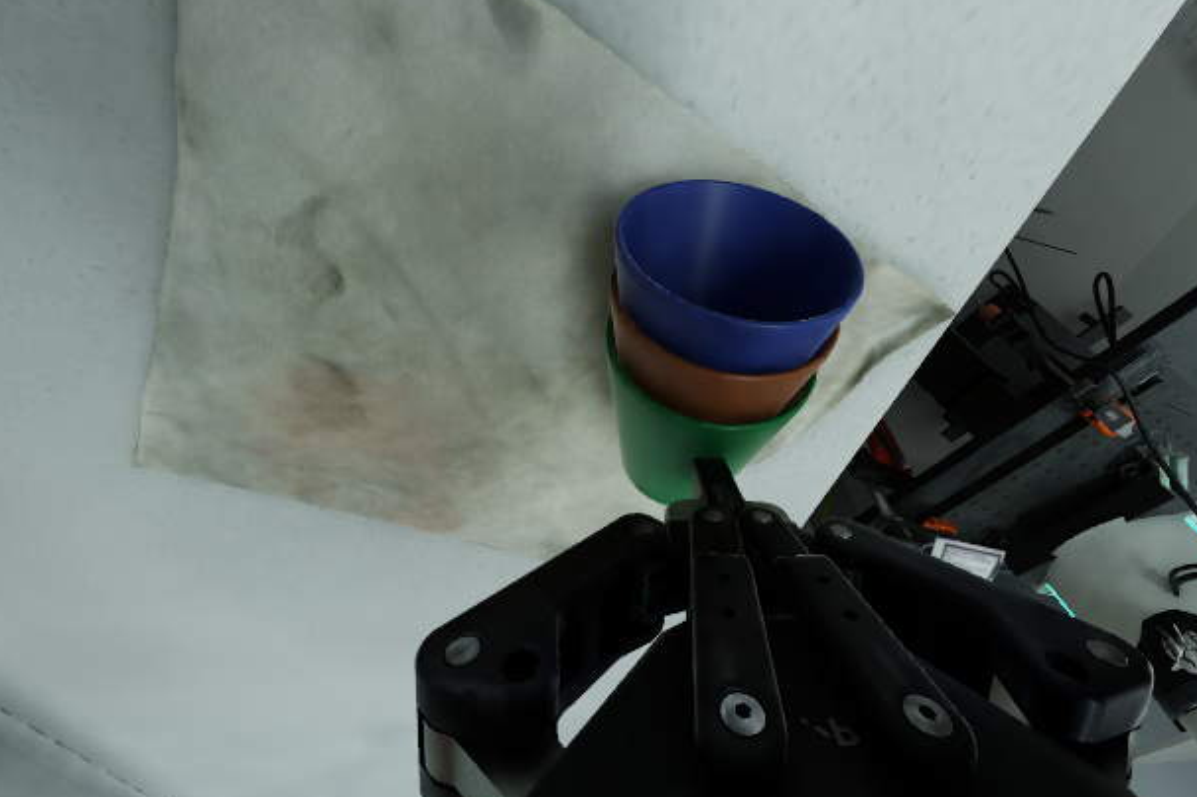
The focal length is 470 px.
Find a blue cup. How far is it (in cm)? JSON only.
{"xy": [750, 281], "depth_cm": 19.1}
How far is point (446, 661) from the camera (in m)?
0.074
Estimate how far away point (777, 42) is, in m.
0.155
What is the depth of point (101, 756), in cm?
48.8
